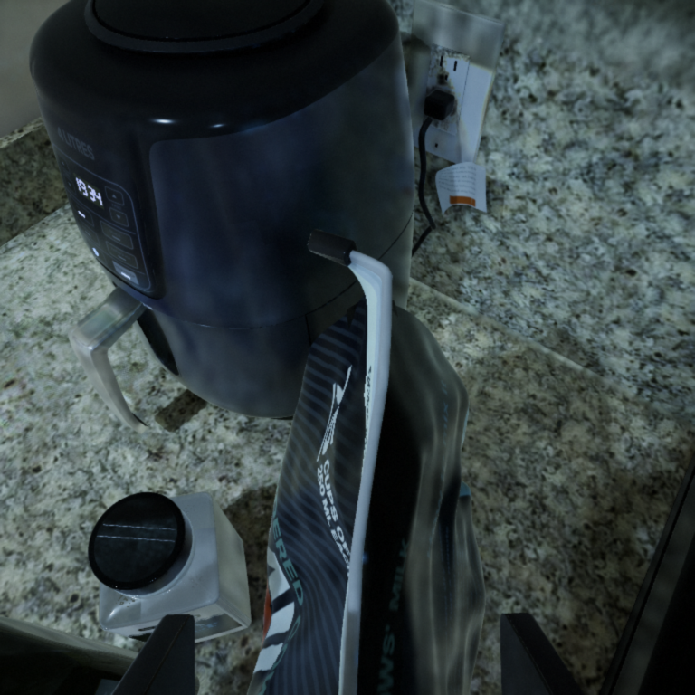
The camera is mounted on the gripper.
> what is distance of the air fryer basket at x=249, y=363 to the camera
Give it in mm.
It's about 414 mm away.
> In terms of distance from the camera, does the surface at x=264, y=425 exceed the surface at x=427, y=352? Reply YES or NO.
YES.
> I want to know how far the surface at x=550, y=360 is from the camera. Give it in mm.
Depth: 563 mm.
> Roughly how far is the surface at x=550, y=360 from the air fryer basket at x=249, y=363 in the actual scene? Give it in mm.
Around 333 mm.
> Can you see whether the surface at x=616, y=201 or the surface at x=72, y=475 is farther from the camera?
The surface at x=72, y=475 is the farther one.
